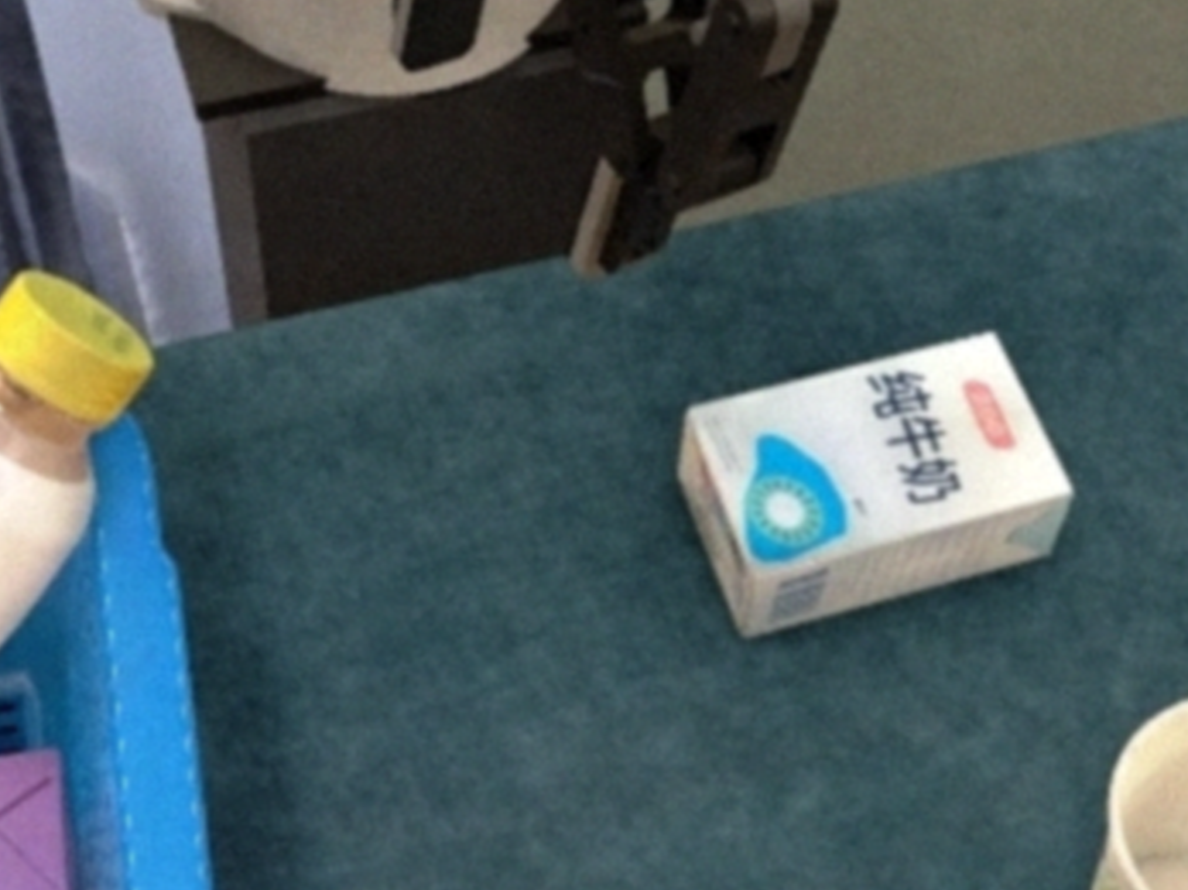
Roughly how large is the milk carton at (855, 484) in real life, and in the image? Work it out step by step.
Actual size ~ 11.3 cm
Endpoints: (698, 528), (1043, 434)
Apparent size = sqrt((1043 - 698)**2 + (528 - 434)**2) = 358 px
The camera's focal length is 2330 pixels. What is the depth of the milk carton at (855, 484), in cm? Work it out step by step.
Depth = focal length * actual size / apparent size = 2330 * 11.3 / 358 = 73.5 cm
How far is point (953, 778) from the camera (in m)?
0.71
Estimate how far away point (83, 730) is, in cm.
65.0
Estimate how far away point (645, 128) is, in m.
0.52
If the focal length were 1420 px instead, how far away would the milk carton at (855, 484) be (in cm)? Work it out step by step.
Depth = focal length * actual size / apparent size = 1420 * 11.3 / 358 = 44.8 cm
